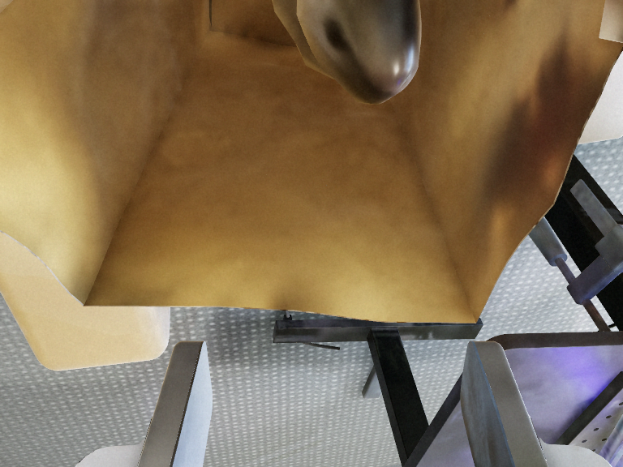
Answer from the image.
**Question:** Depth of the spot at pixel 574,385 minus depth of the spot at pixel 20,296? (in cm) Format: JSON
**Answer:** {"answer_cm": 14.3}

**Question:** Between the spot at pixel 143,368 and the spot at pixel 318,223, which is nearer the lens? Format: JSON
**Answer:** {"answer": "spot at pixel 318,223"}

**Question:** Which is the far one, the spot at pixel 41,147 or the spot at pixel 267,379? Format: JSON
**Answer:** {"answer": "spot at pixel 267,379"}

**Question:** Guess how far the spot at pixel 37,410 is from the lens. (in cm) Format: JSON
**Answer:** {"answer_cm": 174.3}

